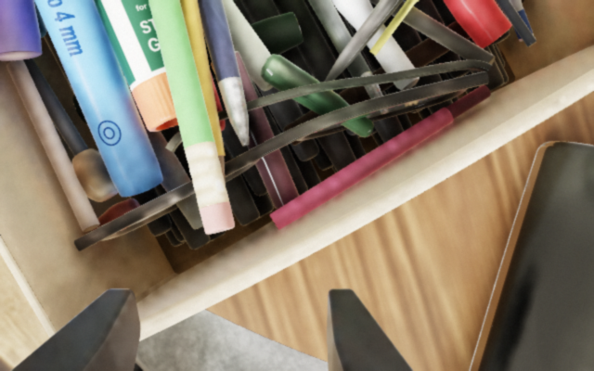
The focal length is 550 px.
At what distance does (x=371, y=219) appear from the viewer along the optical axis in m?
0.145

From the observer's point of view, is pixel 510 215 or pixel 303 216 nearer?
pixel 303 216

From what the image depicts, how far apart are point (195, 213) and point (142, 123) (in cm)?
3.8

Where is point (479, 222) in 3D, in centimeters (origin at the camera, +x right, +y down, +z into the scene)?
(8.2, 1.6, 24.9)

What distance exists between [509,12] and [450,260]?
11.1 centimetres

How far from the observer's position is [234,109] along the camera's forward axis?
172 millimetres

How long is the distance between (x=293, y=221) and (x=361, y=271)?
0.070 metres

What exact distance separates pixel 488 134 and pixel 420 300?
12.3 centimetres

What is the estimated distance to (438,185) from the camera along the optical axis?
0.819 ft

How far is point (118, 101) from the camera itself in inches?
7.05

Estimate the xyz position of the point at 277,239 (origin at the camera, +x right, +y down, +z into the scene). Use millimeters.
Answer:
(-6, 17, 170)

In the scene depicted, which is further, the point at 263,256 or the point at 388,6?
the point at 388,6

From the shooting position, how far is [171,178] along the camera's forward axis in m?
0.201

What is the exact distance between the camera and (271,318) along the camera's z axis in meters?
0.251

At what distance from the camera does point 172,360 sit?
0.765 m

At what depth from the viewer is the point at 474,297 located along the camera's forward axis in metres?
0.249

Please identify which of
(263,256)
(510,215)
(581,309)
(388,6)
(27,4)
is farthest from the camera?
(510,215)
